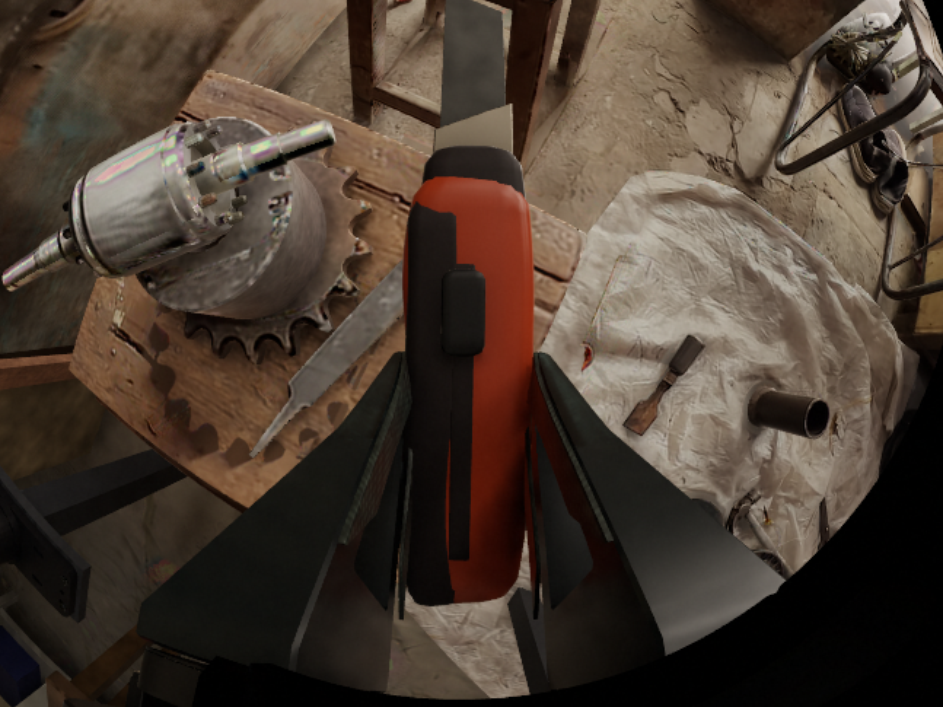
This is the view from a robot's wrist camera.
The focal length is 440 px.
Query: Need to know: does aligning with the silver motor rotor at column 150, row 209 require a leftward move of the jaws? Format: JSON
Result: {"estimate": true}
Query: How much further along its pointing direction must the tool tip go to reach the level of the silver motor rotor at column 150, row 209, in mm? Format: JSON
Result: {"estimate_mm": 52}
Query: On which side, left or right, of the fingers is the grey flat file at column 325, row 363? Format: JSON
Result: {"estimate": "left"}
